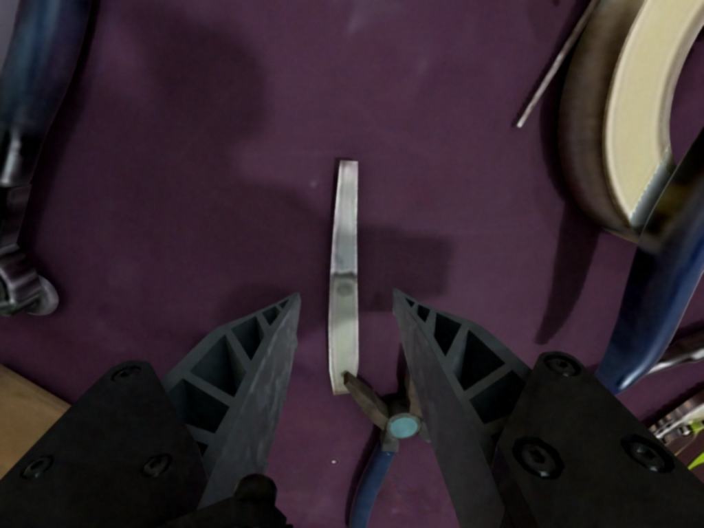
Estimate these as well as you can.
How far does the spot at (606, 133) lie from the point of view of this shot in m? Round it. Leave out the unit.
0.09
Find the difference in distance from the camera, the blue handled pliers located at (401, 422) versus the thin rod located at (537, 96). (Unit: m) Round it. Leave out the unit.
0.04
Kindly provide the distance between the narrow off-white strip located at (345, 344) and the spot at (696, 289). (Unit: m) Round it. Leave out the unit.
0.16
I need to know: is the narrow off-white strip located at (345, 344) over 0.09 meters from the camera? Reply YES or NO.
YES
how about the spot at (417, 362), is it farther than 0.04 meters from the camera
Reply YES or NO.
YES
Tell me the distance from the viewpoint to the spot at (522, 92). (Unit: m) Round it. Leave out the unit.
0.11
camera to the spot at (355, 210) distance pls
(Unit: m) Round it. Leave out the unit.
0.12
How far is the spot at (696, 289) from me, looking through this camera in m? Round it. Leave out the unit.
0.14
